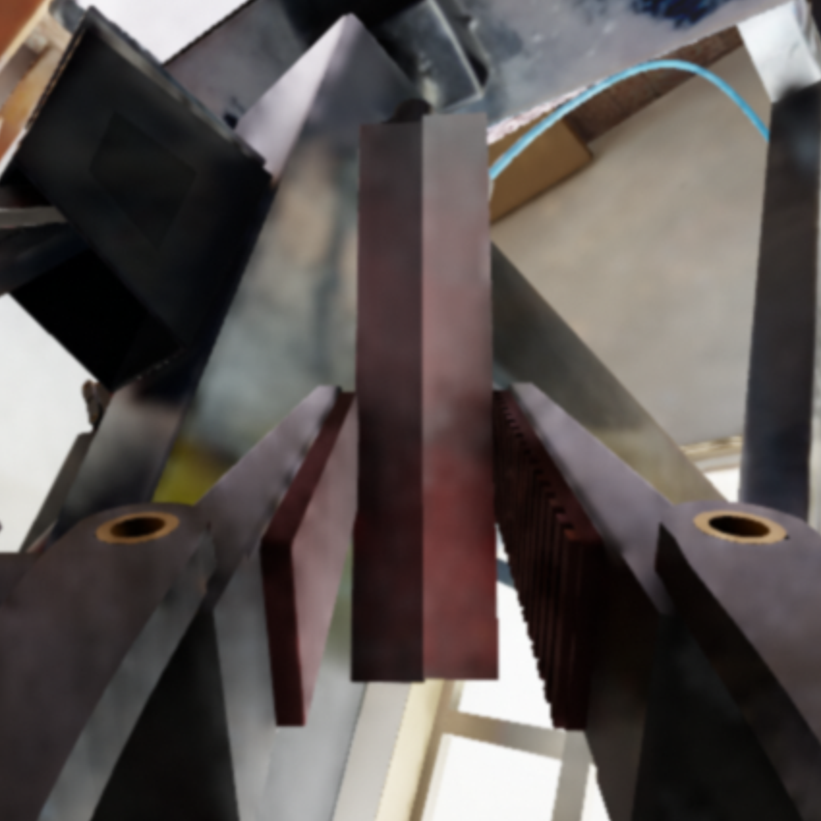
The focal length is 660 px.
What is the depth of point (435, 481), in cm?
12.4
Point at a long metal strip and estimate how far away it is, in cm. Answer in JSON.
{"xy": [379, 259], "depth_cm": 13.4}
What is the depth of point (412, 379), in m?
0.129
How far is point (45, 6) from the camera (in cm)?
119.7
